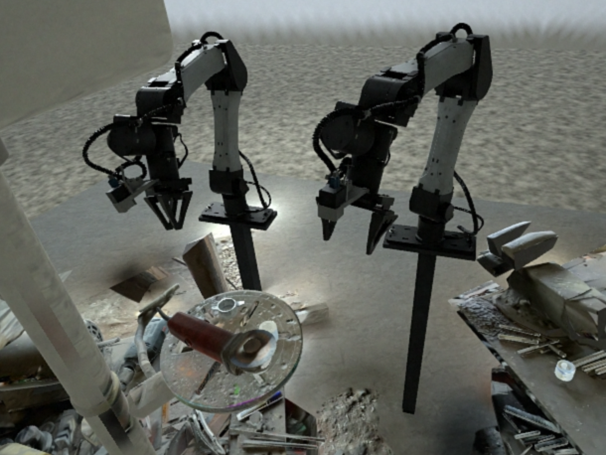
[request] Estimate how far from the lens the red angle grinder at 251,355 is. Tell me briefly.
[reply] The z-distance from the camera to the red angle grinder at 251,355 is 69.4 cm.
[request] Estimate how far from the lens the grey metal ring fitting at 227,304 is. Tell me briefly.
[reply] The z-distance from the camera to the grey metal ring fitting at 227,304 is 88.1 cm.
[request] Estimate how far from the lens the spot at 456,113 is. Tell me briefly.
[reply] The z-distance from the camera to the spot at 456,113 is 81.2 cm.
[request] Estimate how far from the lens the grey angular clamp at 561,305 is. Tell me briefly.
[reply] The z-distance from the camera to the grey angular clamp at 561,305 is 91.8 cm.
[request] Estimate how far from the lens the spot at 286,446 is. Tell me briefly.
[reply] The z-distance from the camera to the spot at 286,446 is 107.6 cm.
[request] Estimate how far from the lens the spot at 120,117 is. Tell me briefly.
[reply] The z-distance from the camera to the spot at 120,117 is 72.3 cm.
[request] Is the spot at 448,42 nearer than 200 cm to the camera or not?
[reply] Yes
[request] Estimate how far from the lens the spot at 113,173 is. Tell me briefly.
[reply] The spot at 113,173 lies at roughly 75.7 cm from the camera.
